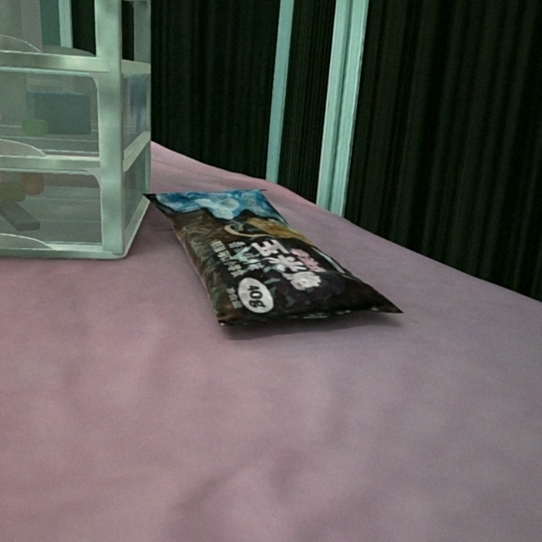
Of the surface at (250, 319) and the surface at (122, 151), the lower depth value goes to the surface at (250, 319).
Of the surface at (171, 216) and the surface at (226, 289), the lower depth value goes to the surface at (226, 289).
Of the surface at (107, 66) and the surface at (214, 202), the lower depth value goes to the surface at (107, 66).
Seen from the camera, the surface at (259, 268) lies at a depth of 12.9 in.
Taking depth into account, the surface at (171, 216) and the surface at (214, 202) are 1.4 in apart.
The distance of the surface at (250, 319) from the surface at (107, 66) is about 7.3 in.
